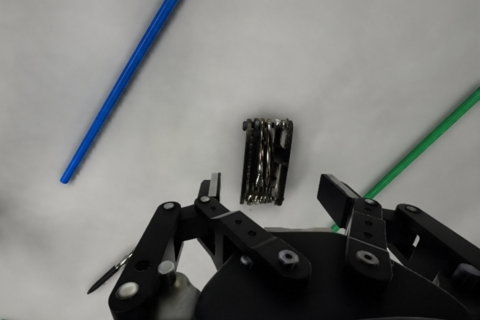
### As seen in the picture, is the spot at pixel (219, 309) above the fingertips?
no

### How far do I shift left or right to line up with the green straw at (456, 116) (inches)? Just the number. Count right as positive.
7.3

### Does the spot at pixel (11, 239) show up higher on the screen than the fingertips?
no

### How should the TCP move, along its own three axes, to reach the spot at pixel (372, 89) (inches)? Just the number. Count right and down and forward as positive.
[4.2, -2.6, 2.4]

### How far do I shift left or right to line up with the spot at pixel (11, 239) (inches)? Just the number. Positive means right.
-12.4

